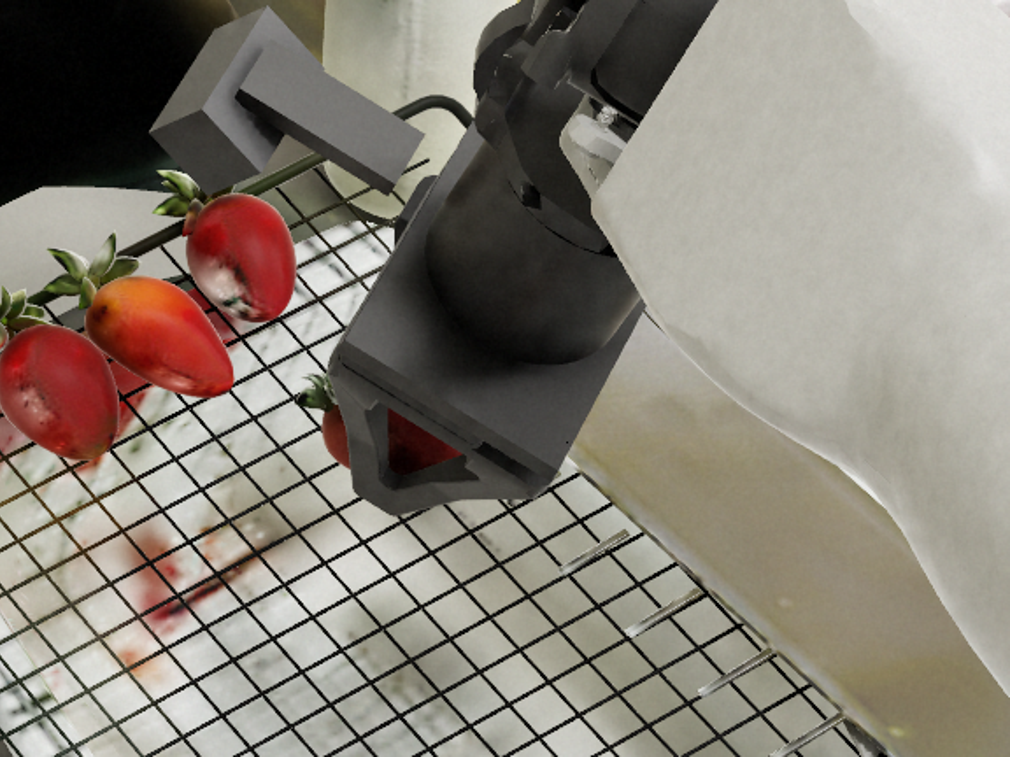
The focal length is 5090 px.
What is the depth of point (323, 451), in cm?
155.2
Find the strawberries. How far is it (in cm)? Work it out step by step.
Pixel: (65, 391)
Endpoints: (4, 415), (83, 335)
Span in the image = sqrt((83 - 4)**2 + (415 - 335)**2) = 112 px
Real span ~ 3.3 cm
Distance = focal length * real span / span in the image = 5090 * 3.3 / 112 = 150.0 cm
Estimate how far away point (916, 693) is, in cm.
141.5
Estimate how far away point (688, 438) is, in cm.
147.1
